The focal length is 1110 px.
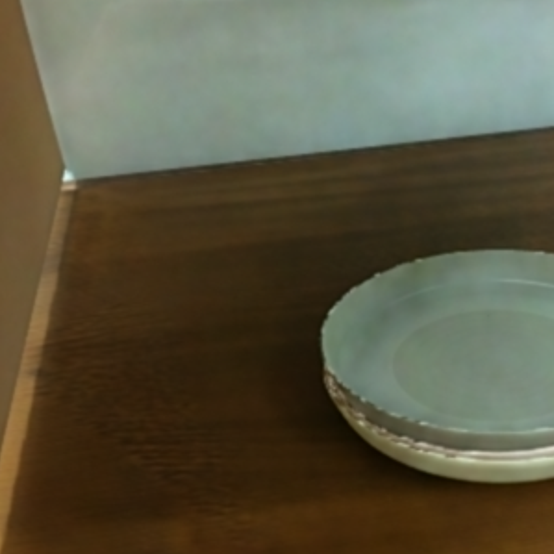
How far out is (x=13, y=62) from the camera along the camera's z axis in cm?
76.4

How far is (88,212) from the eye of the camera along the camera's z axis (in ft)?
2.75

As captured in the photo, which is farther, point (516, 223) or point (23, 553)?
point (516, 223)

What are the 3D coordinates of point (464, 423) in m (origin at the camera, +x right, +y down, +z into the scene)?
(0.091, 0.072, 0.538)

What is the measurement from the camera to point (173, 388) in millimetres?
626

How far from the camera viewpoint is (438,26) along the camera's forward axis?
0.86 m

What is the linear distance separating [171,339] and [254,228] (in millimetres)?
147

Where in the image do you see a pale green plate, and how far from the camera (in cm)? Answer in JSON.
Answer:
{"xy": [469, 338], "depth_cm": 60.7}

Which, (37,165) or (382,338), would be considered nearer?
(382,338)

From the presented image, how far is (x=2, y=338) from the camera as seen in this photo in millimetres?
615

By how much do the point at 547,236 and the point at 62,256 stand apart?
333 millimetres

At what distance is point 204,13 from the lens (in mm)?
838

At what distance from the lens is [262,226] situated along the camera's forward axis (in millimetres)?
791

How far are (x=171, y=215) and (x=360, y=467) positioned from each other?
1.072ft

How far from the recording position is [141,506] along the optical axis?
1.775 feet

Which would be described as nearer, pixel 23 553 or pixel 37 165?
pixel 23 553

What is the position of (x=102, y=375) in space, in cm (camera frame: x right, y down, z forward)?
(-9.9, 5.6, 64.4)

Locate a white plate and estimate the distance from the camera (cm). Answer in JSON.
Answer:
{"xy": [519, 473], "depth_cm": 51.0}

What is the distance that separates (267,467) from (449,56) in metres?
0.44
